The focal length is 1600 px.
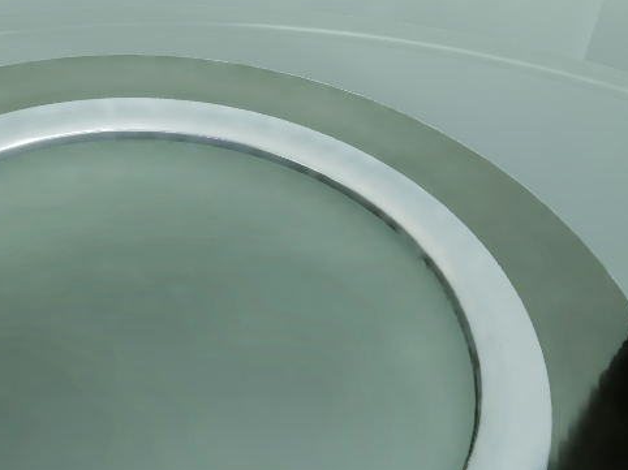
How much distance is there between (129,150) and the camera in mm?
75

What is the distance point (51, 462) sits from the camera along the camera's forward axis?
61mm

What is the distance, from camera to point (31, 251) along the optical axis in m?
0.069

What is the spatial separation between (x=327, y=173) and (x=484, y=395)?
0.047ft

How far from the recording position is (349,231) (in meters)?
0.073

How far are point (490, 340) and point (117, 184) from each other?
1.8cm

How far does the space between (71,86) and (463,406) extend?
0.088 feet

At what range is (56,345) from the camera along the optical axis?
0.065m

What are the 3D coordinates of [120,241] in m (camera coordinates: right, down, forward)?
(-0.008, 0.000, 0.070)

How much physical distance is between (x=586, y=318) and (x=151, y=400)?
0.067 ft

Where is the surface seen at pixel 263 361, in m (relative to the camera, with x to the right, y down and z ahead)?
(-0.002, 0.005, 0.066)

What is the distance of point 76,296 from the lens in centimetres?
6.7

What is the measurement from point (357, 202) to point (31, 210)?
0.049ft

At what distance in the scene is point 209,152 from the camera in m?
0.076

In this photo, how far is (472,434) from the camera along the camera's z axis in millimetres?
65

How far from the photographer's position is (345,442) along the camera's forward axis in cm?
6.3

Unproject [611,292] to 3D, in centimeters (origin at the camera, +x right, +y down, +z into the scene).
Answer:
(1.3, 0.3, 7.4)
